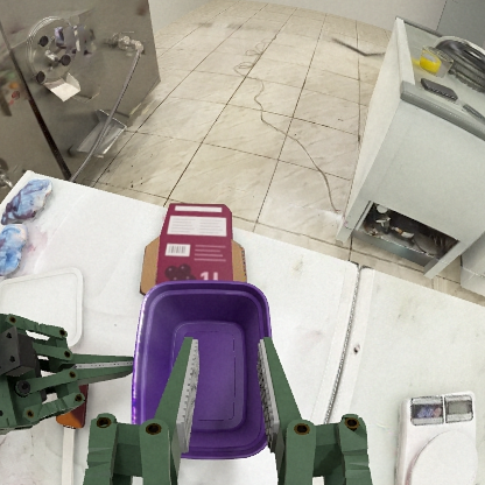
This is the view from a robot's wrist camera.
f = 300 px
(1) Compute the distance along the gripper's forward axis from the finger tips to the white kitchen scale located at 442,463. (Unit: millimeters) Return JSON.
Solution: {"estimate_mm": 24}
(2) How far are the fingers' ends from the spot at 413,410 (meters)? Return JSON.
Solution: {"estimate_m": 0.310}
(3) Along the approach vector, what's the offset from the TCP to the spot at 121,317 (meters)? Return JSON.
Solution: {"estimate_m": 0.215}
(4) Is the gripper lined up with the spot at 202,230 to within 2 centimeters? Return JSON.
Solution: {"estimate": false}
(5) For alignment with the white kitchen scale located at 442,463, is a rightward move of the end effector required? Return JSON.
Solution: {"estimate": true}
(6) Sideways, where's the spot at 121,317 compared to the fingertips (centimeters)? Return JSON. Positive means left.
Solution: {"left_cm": 15.1}
